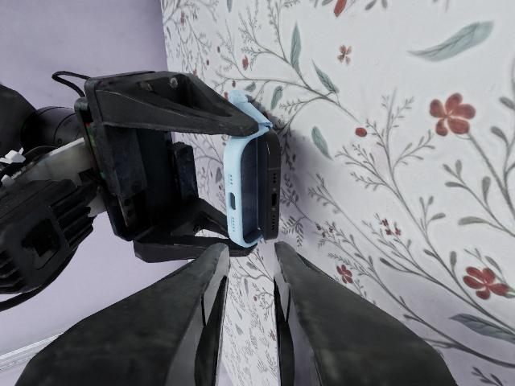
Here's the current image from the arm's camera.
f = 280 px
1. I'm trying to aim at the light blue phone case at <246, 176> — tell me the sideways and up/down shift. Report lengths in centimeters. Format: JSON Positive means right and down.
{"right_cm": -0.4, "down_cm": -1.0}
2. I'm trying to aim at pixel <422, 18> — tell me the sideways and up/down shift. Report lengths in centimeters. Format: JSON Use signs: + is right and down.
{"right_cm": 7.4, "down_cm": -9.0}
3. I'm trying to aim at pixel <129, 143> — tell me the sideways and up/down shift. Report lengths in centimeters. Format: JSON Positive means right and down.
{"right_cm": -7.5, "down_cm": -2.8}
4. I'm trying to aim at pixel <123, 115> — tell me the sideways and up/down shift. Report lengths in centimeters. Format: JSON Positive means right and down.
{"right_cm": -6.7, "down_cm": -4.8}
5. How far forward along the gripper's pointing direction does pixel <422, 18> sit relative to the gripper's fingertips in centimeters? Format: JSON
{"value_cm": 4.6}
